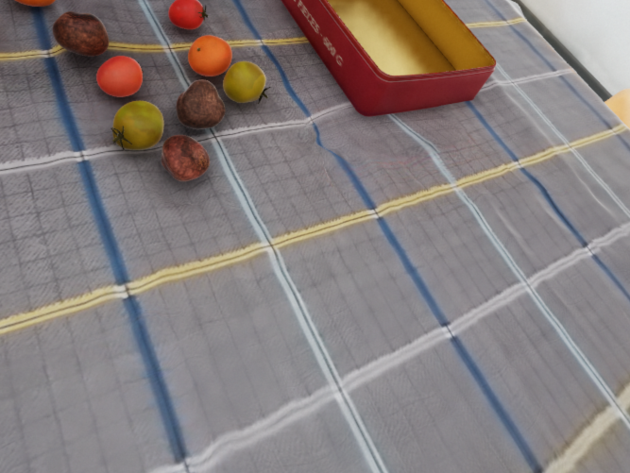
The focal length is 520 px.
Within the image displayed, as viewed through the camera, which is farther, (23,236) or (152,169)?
(152,169)

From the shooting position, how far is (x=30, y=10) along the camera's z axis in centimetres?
42.9

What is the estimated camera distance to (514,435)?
15.25 inches

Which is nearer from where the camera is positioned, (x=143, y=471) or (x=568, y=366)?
(x=143, y=471)

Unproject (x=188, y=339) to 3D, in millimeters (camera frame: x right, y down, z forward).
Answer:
(-78, 61, 338)

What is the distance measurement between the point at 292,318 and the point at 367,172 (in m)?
0.164

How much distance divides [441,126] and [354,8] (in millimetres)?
194

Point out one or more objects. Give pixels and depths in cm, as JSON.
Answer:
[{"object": "reddish-brown vegetable", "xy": [193, 157], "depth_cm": 37.6}, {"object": "green tomato", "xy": [247, 75], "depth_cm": 43.4}]

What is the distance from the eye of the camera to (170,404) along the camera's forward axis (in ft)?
1.043

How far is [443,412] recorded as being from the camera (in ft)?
1.240

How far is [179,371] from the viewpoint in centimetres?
32.7

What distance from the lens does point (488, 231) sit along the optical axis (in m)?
0.488

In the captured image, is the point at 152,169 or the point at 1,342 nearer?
the point at 1,342

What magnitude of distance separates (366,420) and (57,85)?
338 millimetres

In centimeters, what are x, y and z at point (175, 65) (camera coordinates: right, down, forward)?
(-12.8, -15.8, 46.0)

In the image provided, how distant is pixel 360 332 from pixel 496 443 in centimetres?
11.5

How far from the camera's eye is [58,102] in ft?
1.285

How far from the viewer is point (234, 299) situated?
365mm
